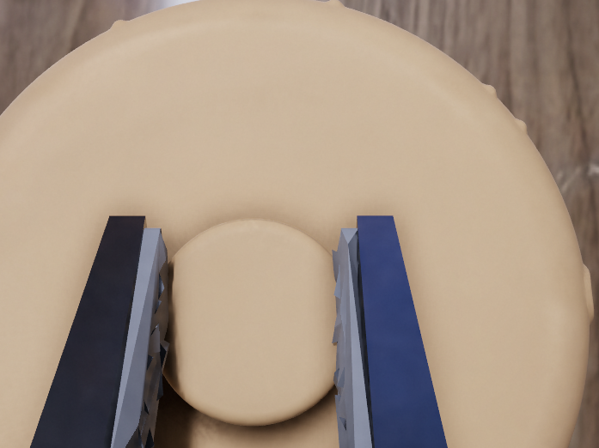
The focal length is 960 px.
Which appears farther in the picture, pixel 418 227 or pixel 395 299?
pixel 418 227

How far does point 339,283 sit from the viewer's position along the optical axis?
113 mm

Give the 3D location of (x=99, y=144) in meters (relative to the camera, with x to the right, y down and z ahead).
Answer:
(-0.027, -0.011, 0.129)

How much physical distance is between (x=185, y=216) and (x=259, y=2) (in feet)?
0.10

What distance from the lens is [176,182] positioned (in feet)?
0.42

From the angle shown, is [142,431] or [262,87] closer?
[142,431]

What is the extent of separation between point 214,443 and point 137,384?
0.101 ft

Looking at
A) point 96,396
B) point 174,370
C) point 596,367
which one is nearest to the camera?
point 96,396

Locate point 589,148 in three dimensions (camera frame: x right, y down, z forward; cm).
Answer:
(7.6, -2.0, 25.3)

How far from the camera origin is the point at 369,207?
0.423 feet

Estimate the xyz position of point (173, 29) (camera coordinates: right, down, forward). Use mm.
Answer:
(-17, -27, 131)

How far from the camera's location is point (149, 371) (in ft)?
0.34

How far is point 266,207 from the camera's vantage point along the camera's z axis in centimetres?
12.9

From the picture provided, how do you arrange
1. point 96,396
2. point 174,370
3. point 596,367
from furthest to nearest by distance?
point 596,367, point 174,370, point 96,396

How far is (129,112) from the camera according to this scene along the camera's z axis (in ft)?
0.43

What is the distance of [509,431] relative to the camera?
12.7 centimetres

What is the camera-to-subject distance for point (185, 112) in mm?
130

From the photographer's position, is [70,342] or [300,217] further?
[300,217]

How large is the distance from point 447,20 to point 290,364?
16.0cm

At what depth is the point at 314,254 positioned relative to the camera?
11.9 centimetres

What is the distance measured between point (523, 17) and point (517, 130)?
5.23 inches

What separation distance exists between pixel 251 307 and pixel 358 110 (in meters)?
0.03
